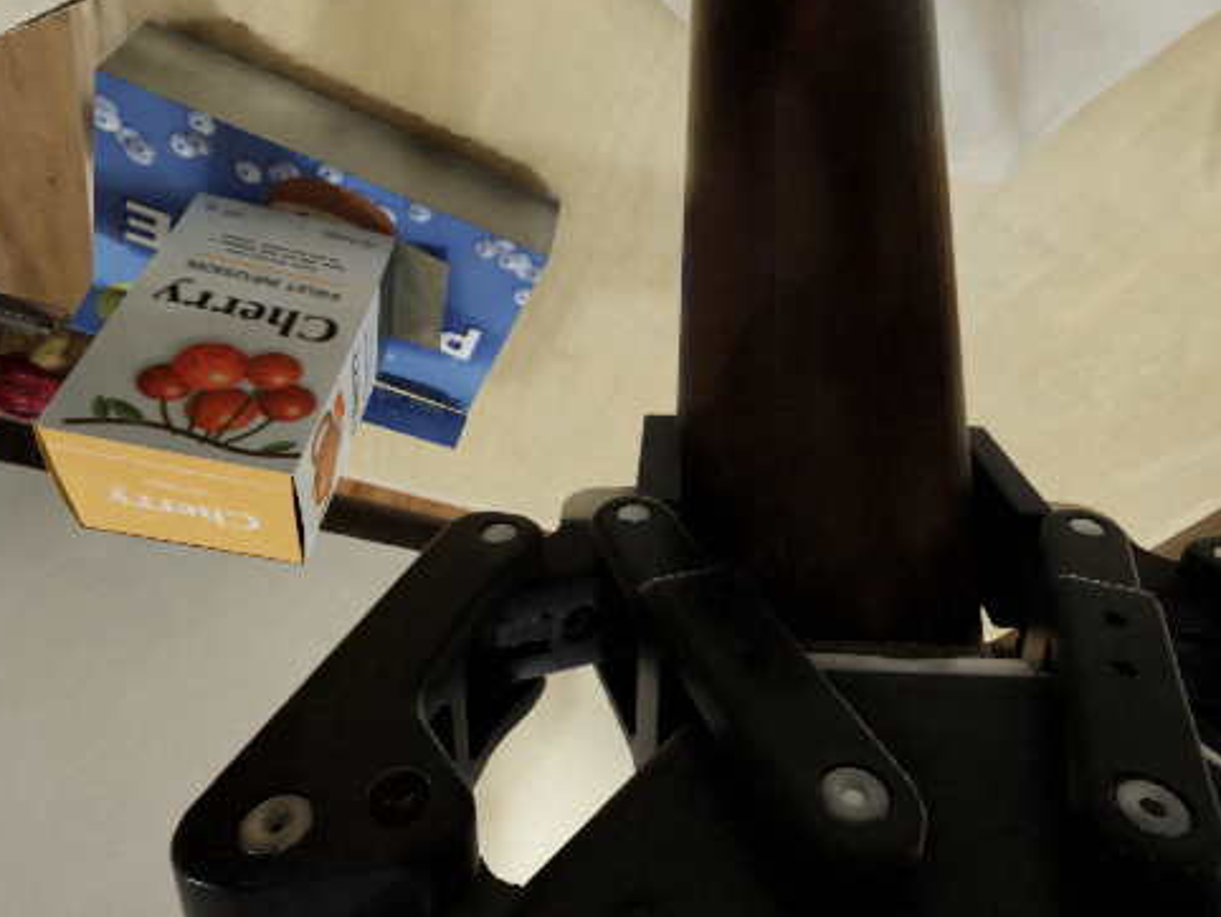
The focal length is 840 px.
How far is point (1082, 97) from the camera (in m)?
0.338
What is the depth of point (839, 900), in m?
0.069
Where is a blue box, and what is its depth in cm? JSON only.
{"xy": [160, 112], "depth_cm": 34.4}
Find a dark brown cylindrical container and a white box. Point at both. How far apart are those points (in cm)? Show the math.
Dark brown cylindrical container: pixel (776, 56), depth ~ 15.6 cm
White box: pixel (252, 302), depth ~ 34.0 cm
Offset across the image ~ 19.7 cm
Depth offset = 34.0 - 15.6 = 18.4 cm
Distance = sqrt(offset across the image**2 + depth offset**2) = sqrt(19.7**2 + 18.4**2) = 27.0 cm
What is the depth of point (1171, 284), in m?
0.458
